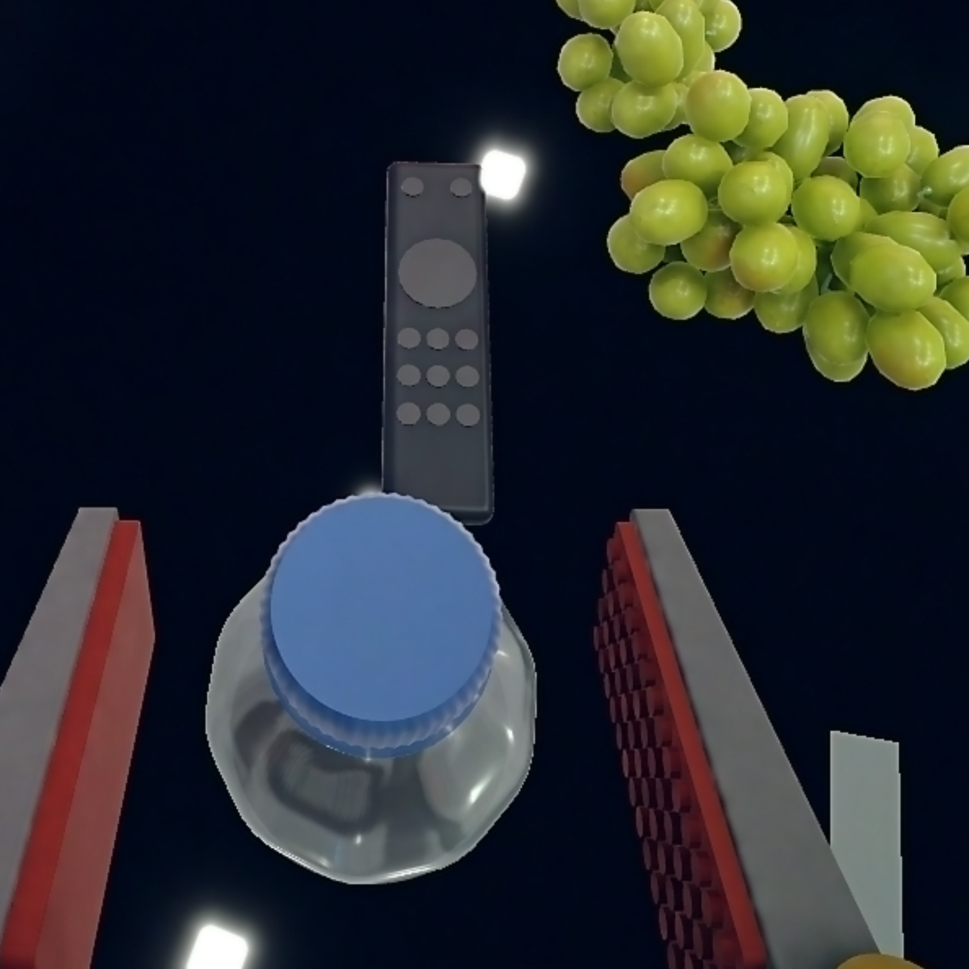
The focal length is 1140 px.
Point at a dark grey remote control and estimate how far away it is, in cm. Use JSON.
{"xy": [431, 433], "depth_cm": 38.3}
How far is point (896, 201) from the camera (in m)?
0.395
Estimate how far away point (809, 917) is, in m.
0.098
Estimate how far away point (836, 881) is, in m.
0.101
